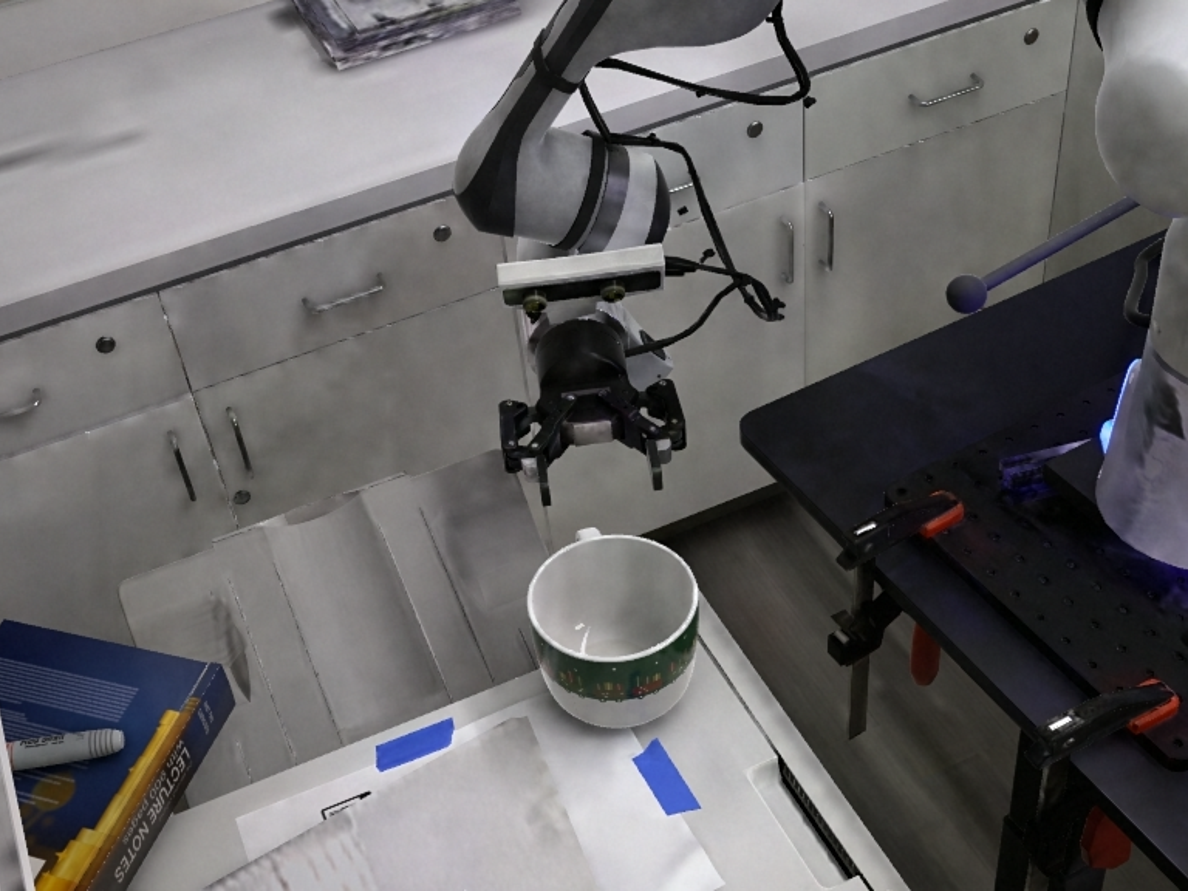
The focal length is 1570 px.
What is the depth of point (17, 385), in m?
1.919
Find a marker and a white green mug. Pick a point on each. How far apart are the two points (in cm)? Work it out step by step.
Marker: pixel (70, 752), depth: about 108.3 cm
White green mug: pixel (628, 624), depth: about 118.0 cm
Offset across the image: about 39.7 cm
Depth offset = 118.0 - 108.3 = 9.7 cm
Total distance = sqrt(offset across the image^2 + depth offset^2) = sqrt(39.7^2 + 9.7^2) = 40.9 cm
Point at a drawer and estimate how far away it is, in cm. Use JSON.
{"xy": [316, 288], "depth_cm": 200.8}
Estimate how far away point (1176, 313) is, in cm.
96.6
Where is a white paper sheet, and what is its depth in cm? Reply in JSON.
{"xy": [645, 826], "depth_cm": 105.9}
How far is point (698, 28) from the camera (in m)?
1.171
